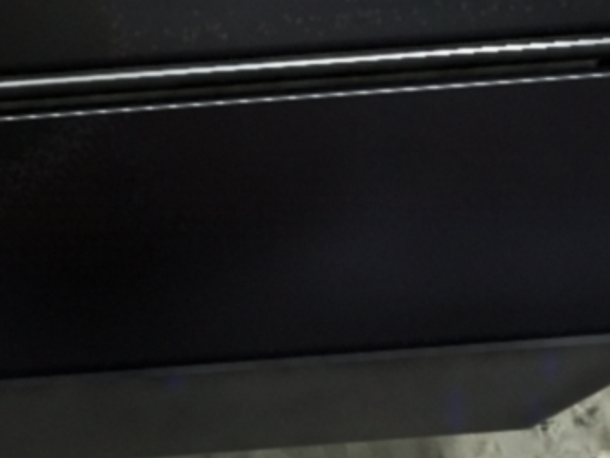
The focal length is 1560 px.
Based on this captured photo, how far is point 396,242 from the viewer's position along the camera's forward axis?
14.3 cm

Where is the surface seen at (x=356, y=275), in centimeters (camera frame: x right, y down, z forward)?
(0.5, 0.4, 14.3)

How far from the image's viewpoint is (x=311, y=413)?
0.151 metres

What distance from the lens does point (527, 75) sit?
145 millimetres

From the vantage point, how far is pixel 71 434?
5.98 inches

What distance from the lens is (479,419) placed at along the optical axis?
0.508 feet

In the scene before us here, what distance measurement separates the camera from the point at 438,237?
0.469ft

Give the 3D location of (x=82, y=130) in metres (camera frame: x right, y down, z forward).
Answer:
(-0.021, -0.009, 0.144)

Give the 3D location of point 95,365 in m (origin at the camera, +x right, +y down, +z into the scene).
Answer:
(-0.019, 0.012, 0.142)

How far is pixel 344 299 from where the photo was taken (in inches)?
5.61

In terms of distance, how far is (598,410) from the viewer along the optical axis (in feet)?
1.370

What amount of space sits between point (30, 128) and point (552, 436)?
0.967 feet

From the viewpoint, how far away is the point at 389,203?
14.3 centimetres
